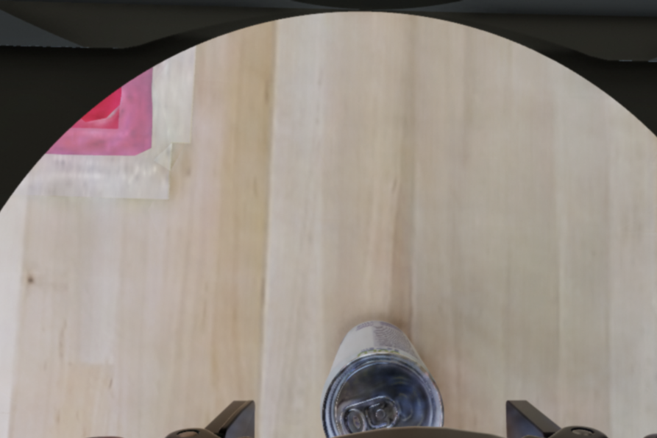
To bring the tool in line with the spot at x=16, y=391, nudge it left.
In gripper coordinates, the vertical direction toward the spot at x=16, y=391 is down.
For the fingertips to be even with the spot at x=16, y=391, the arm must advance 15 cm.
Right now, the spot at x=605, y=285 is 23 cm from the gripper tips.
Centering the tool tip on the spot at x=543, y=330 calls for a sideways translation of 11 cm right.
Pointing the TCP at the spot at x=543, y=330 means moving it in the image up.
